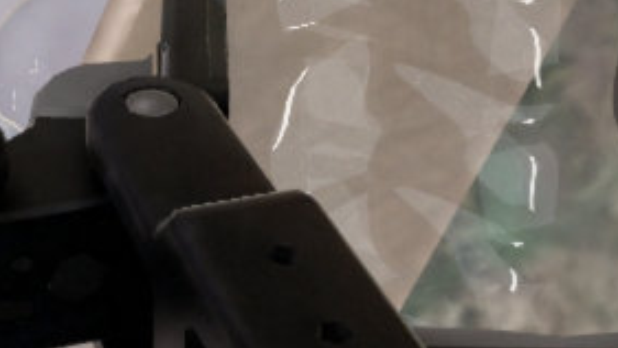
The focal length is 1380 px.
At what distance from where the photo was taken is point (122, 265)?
0.121 meters

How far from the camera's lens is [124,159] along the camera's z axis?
0.373 ft

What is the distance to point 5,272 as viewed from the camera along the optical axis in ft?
0.383

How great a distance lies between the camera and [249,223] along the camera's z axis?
0.327 feet

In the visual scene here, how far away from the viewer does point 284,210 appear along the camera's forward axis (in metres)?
0.102

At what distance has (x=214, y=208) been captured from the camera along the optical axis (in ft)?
0.333

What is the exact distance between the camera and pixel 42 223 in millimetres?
116

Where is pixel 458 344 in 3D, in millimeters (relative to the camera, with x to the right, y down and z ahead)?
(11, 13, 102)

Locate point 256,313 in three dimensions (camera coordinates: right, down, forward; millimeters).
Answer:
(-4, 9, 91)

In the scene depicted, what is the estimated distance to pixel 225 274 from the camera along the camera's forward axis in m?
0.095

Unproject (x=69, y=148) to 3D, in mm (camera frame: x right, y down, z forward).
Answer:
(-22, -2, 125)

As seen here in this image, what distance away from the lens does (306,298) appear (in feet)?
0.304
